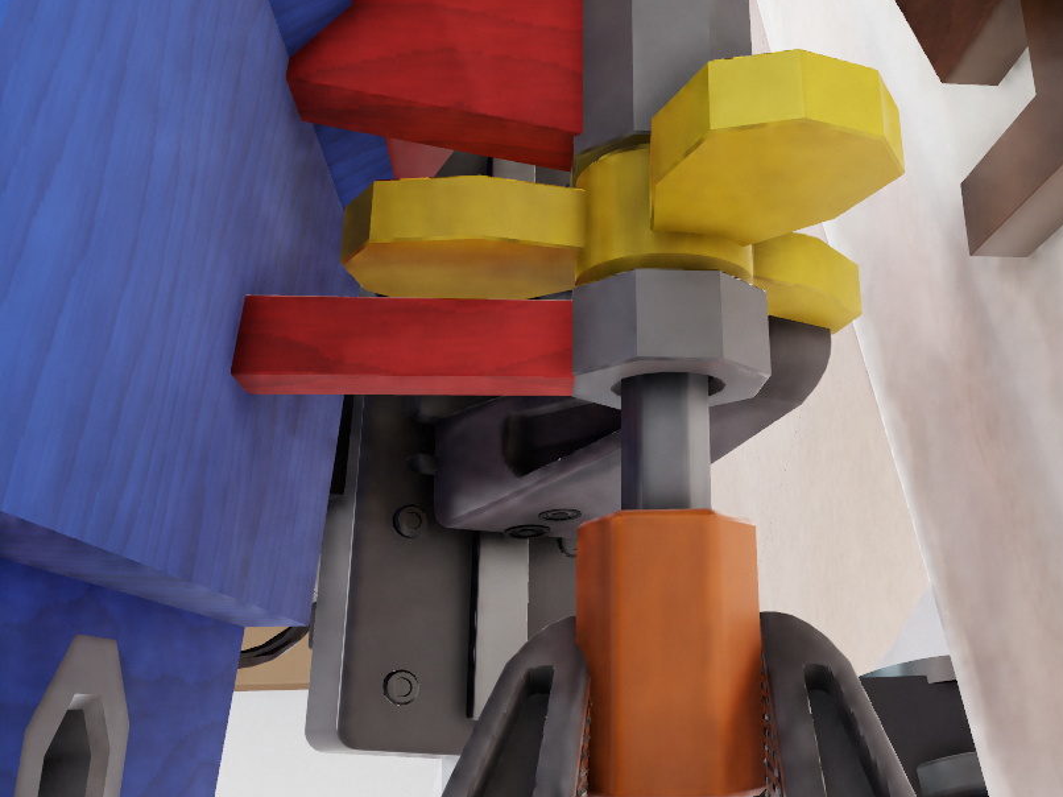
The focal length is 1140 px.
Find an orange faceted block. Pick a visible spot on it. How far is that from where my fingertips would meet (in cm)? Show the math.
Where the fingertips would meet: pixel (675, 659), depth ~ 11.2 cm
Orange faceted block: pixel (690, 715), depth ~ 9.8 cm
Forward = object depth - fingertip depth = 9.8 - 11.2 = -1.4 cm
Right of the fingertips ~ 0.1 cm
Down from the fingertips ~ 0.0 cm
Distance = sqrt(forward**2 + right**2 + down**2) = sqrt((-1.4)**2 + 0.1**2 + 0.0**2) = 1.4 cm
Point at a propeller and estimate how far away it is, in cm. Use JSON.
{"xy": [759, 162], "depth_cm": 9.9}
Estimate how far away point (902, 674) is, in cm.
39.1
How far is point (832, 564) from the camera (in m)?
1.794
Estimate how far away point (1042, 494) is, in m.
0.192
